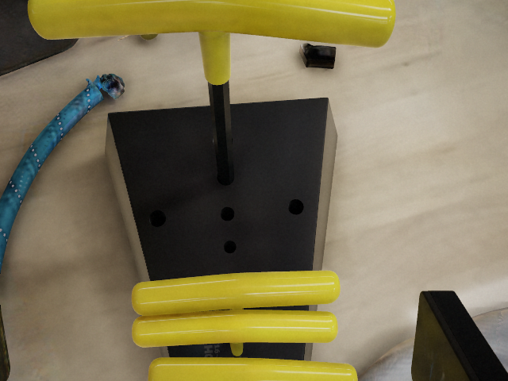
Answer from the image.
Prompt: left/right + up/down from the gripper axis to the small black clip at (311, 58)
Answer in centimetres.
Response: right: 4.9cm / up: 2.0cm

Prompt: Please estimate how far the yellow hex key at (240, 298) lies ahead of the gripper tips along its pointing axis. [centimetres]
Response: around 7.2cm

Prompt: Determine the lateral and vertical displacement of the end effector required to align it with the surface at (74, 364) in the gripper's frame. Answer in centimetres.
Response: left: 9.1cm / down: 13.1cm

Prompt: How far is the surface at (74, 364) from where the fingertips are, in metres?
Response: around 0.225m

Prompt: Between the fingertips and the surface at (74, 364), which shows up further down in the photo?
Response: the surface at (74, 364)

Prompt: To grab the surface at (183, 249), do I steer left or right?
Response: left

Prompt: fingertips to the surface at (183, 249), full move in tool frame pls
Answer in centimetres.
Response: left: 2.9cm / down: 6.9cm / forward: 17.4cm

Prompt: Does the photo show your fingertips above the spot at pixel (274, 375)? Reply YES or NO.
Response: YES

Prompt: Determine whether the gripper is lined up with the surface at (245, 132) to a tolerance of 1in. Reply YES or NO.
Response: YES

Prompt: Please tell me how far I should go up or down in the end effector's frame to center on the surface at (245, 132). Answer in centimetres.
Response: down: 1.2cm

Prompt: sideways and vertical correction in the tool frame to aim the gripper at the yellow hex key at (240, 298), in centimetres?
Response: right: 0.4cm / down: 4.0cm

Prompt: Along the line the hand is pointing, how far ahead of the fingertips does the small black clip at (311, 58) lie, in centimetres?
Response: around 30.1cm

